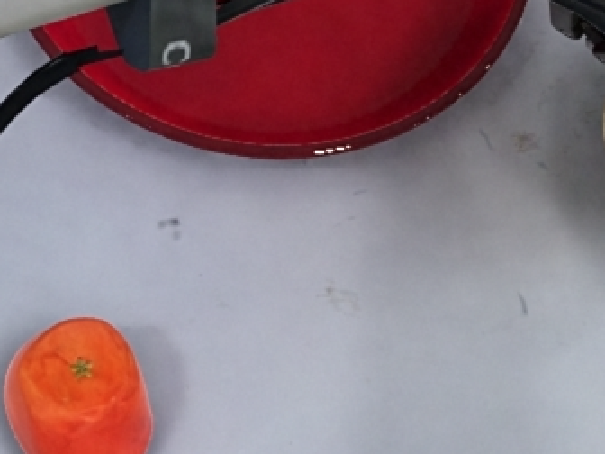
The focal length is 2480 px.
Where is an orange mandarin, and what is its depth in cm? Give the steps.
Pixel: (63, 413)
Edge pixels: (16, 436), (142, 373)
Size in the image = sqrt((142 - 16)**2 + (436 - 373)**2) = 141 px
Real size ~ 5.6 cm
Depth = focal length * real size / size in the image = 2480 * 5.6 / 141 = 98.5 cm
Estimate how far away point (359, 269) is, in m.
1.087
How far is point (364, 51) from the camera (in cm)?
114.2
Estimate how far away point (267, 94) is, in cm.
112.5
